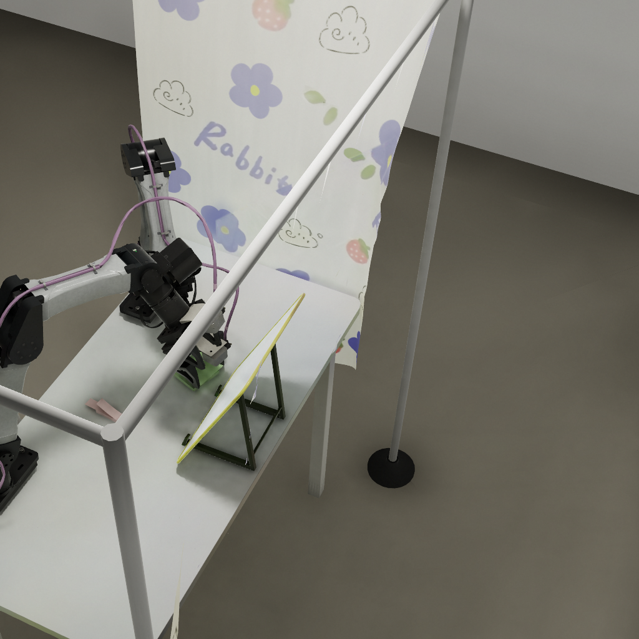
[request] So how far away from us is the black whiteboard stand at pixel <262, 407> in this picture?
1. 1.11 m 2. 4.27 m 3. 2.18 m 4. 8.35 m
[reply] 3
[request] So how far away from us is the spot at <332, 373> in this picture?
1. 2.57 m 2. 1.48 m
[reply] 1
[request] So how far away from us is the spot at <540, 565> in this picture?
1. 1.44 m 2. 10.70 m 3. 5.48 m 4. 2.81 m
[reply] 4
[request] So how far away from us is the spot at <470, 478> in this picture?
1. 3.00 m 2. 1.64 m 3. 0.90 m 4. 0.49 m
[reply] 1
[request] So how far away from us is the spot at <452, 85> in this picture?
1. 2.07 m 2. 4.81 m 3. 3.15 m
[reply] 1
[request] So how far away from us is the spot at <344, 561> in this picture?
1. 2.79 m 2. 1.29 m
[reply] 1
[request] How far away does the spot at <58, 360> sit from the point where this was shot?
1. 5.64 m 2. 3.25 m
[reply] 2
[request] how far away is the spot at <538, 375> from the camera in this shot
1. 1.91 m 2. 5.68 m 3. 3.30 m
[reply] 3
